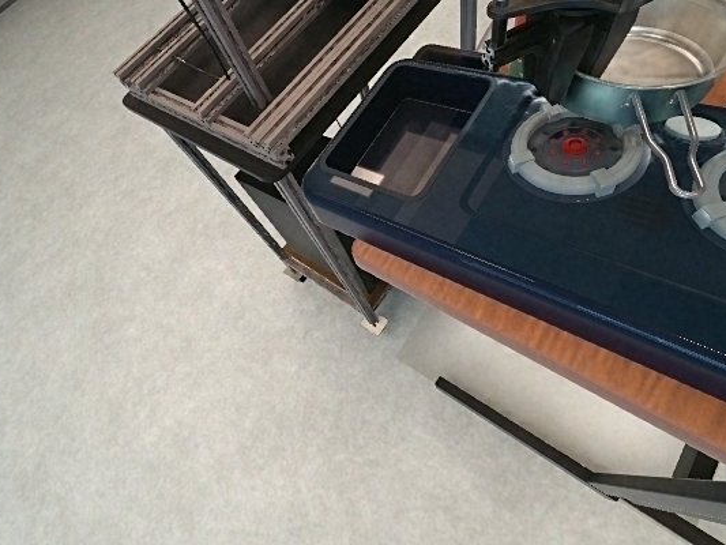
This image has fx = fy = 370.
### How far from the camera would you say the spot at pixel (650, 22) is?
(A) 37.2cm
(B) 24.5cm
(B)

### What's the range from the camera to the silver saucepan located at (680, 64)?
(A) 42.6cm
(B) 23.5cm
(B)

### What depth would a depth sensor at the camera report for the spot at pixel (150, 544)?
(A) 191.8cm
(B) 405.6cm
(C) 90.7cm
(C)

